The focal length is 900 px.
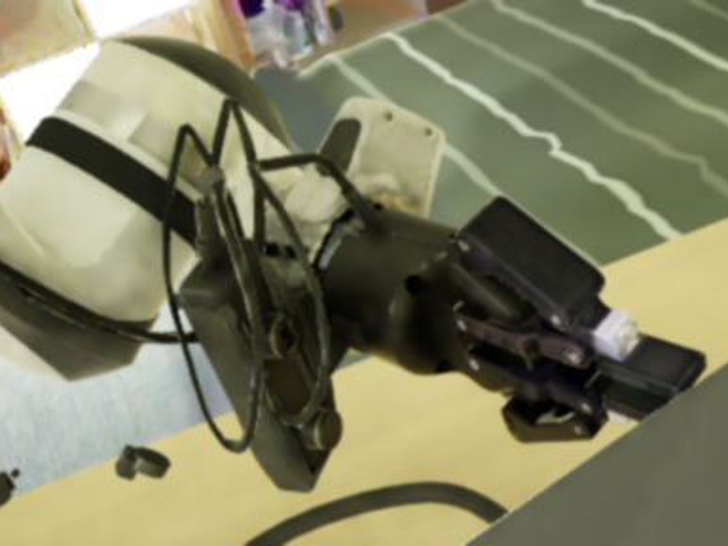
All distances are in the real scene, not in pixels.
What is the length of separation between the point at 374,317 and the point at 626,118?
59.13 inches

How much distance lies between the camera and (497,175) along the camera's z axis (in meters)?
1.73

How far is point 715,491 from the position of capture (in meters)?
0.30

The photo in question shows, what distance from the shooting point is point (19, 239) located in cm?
37.2

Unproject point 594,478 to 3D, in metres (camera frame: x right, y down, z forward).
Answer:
(0.081, 0.072, 0.313)

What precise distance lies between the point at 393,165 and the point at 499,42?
180.5 centimetres

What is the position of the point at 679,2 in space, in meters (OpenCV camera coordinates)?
(0.747, -0.640, 2.104)

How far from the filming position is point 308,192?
1.492 feet

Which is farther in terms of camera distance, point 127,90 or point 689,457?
point 127,90

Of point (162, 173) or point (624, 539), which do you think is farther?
point (162, 173)

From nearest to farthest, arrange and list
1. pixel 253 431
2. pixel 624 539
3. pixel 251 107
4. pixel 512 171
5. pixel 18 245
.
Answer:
pixel 624 539 → pixel 253 431 → pixel 18 245 → pixel 251 107 → pixel 512 171

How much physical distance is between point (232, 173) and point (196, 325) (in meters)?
0.10

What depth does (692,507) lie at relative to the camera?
0.994 ft

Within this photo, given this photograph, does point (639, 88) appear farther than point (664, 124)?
Yes

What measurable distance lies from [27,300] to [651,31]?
190.0cm

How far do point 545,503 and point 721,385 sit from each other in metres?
0.08

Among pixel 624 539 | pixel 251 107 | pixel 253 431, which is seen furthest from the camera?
pixel 251 107

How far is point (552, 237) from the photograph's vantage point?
365mm

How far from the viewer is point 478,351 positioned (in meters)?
0.41

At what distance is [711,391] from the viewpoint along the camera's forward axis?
32.8cm

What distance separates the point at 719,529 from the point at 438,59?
1.97m

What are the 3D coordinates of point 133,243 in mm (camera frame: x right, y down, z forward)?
(-107, -14, 425)

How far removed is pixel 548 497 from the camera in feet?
1.02
